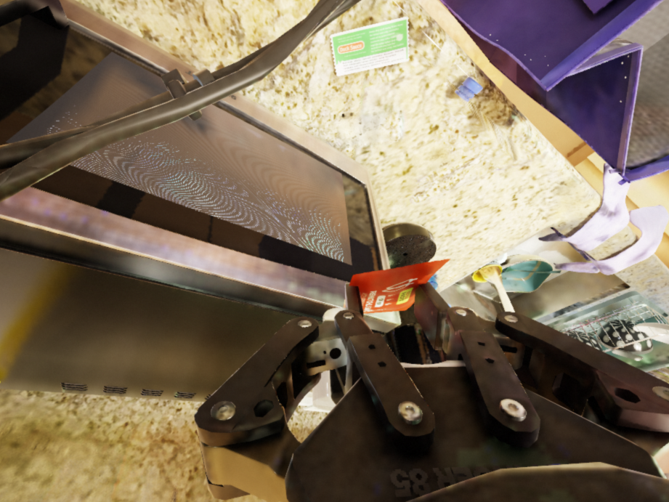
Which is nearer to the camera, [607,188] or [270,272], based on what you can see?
[270,272]

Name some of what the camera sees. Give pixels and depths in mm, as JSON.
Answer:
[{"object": "dish rack", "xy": [582, 320], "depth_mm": 1005}, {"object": "lavender cloth", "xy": [649, 216], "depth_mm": 689}, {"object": "red chili sachet", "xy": [375, 296], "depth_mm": 163}]

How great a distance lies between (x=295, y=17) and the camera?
1.073ft

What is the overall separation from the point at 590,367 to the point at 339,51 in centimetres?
38.3

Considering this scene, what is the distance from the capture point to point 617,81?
0.956ft

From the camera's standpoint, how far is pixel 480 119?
0.43 m

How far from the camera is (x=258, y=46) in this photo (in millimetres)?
346

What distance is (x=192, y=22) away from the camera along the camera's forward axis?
32.6 centimetres

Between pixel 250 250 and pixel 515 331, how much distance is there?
18.5 centimetres

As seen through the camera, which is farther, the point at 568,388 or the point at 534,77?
the point at 534,77

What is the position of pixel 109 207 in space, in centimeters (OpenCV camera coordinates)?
(-14.3, -2.7, 18.9)

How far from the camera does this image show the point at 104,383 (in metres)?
0.35

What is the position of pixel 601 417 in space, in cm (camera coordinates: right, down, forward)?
(7.4, 4.6, 7.7)

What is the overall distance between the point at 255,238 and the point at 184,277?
61 millimetres

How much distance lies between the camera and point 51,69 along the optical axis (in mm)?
226

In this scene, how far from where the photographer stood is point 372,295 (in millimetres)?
162

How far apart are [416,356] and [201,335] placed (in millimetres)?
308

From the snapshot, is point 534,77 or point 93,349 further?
point 93,349
